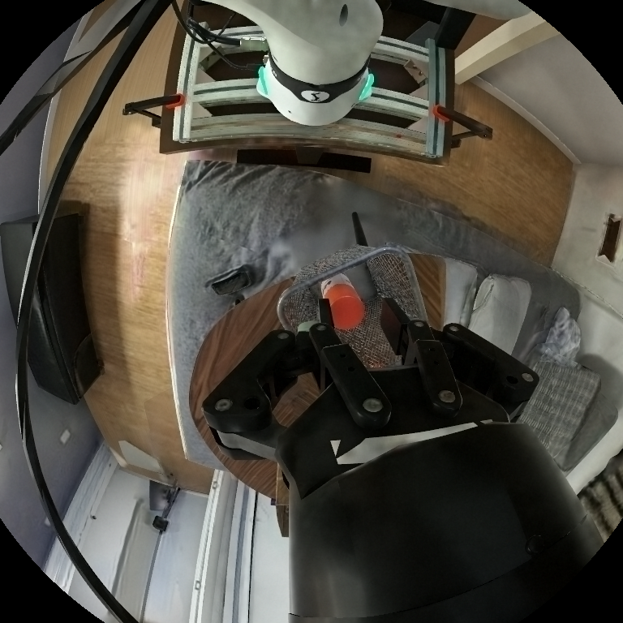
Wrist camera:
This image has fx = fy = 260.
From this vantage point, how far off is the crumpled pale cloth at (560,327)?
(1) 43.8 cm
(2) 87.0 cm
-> 2
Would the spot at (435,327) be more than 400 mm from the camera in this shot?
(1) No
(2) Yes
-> 1
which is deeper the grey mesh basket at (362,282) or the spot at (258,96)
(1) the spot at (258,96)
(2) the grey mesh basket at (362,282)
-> 1
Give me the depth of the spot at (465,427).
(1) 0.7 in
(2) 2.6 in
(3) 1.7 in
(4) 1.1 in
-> 2
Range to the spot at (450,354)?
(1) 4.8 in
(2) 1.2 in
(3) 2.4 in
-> 1
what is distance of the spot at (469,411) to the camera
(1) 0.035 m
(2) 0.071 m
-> 2
